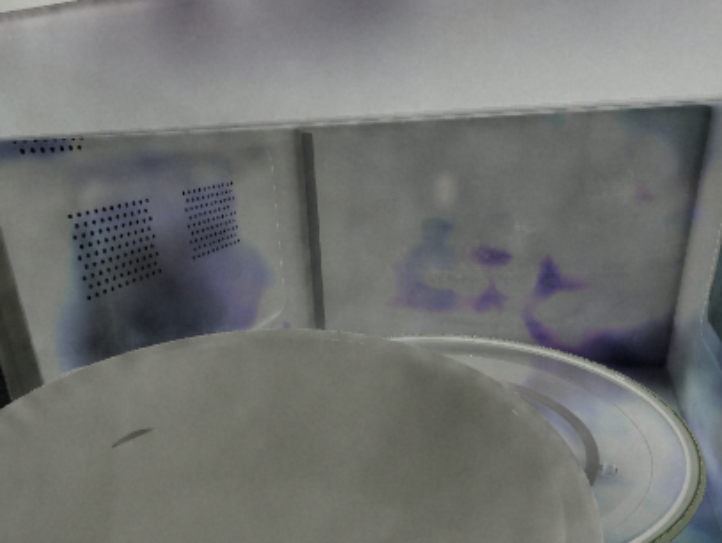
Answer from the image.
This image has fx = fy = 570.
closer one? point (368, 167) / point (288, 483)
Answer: It looks like point (288, 483) is nearer.
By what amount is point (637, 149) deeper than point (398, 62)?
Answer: Point (637, 149) is 9.2 in farther back.
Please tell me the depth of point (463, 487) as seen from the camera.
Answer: Close to 3.6 in.
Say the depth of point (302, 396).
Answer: Point (302, 396) sits about 4.2 in away.
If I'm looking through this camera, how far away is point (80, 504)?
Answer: I'd estimate 3.4 in.
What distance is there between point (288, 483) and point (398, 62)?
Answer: About 4.3 in.
